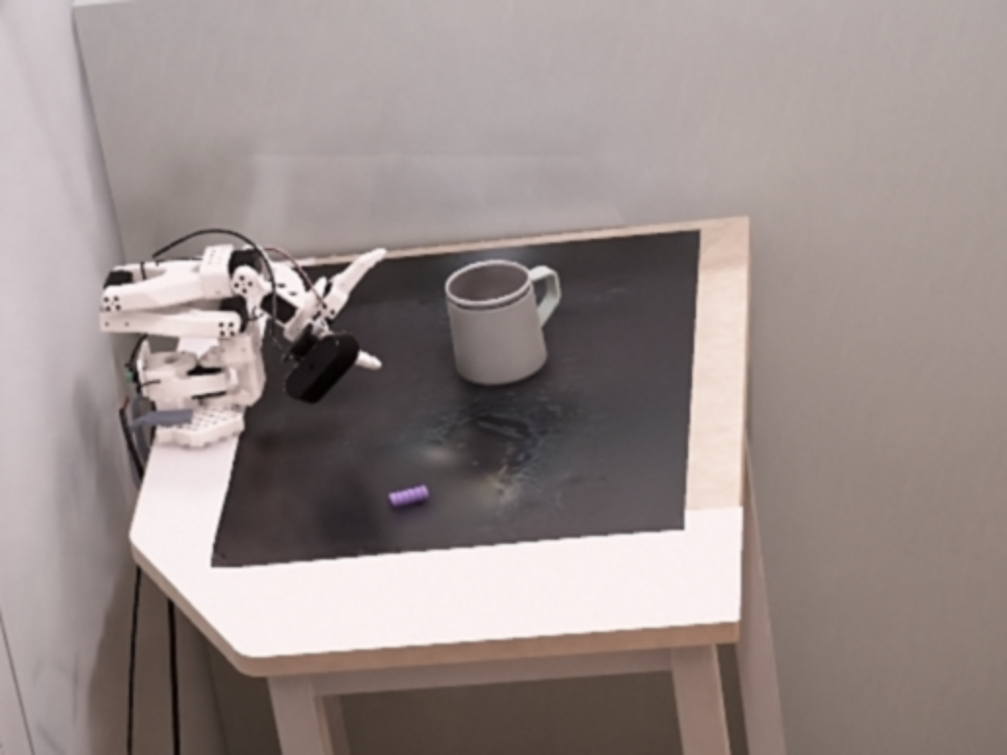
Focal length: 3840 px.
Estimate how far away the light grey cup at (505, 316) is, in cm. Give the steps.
Real size ≈ 12.7 cm
Endpoints: (498, 260), (515, 381)
Size in the image = √((515 - 498)² + (381 - 260)²) = 122 px
Depth = focal length · real size / size in the image = 3840 · 12.7 / 122 = 399.7 cm
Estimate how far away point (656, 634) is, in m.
3.45
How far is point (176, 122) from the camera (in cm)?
410.2
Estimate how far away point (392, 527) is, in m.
3.66
